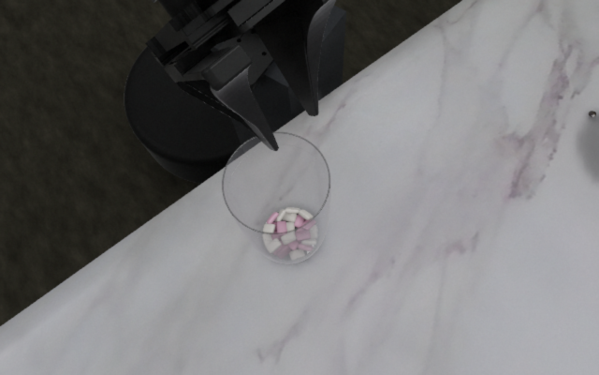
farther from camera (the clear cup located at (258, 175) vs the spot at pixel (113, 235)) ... The spot at pixel (113, 235)
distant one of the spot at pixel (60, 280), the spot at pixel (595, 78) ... The spot at pixel (60, 280)
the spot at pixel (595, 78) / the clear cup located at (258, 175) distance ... 17 inches
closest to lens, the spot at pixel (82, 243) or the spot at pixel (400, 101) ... The spot at pixel (400, 101)
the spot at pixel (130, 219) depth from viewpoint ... 50 inches
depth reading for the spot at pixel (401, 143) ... 21 inches
